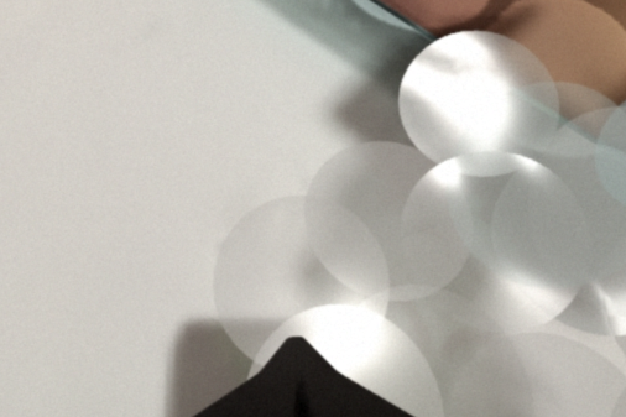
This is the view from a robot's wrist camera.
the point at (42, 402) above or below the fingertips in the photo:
below
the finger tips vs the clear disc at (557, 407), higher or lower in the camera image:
higher
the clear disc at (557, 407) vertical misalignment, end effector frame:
2.3 centimeters down
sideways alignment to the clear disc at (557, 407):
7.7 centimeters right
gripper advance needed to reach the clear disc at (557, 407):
1.2 centimeters
